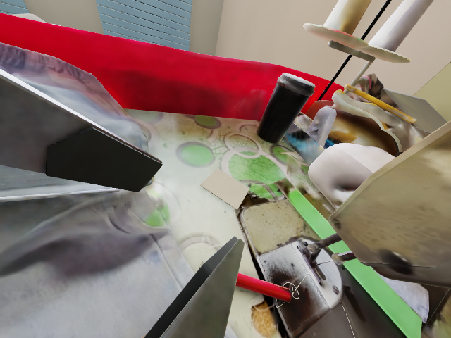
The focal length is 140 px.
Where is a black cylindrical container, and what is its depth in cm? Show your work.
Location: (279, 109)
Edge pixels: (270, 142), (292, 91)
Apparent size = sqrt((292 - 270)^2 + (142 - 91)^2) = 56 px
Physical size: about 11.5 cm
Distance = focal length * physical size / apparent size = 140 * 11.5 / 56 = 28.8 cm
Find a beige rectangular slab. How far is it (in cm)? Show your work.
Location: (225, 183)
Edge pixels: (209, 176), (243, 199)
Apparent size = sqrt((243 - 209)^2 + (199 - 176)^2) = 41 px
Physical size: about 6.3 cm
Distance = focal length * physical size / apparent size = 140 * 6.3 / 41 = 21.5 cm
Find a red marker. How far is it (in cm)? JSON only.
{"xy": [253, 286], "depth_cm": 13.1}
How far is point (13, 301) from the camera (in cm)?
9.3
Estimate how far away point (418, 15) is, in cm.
26.3
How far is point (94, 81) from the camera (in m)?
0.247
